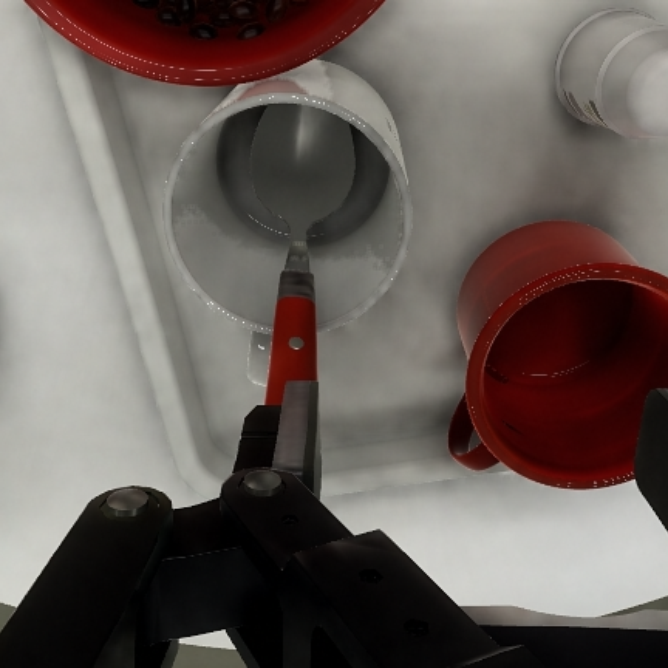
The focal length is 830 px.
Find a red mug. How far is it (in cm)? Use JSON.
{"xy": [529, 398], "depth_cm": 37.1}
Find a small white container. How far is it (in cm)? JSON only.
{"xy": [623, 50], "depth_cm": 27.8}
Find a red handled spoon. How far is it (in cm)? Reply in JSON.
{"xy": [311, 183], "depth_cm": 32.8}
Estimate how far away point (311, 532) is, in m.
0.108
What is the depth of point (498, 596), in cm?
45.4
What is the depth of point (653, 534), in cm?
43.2
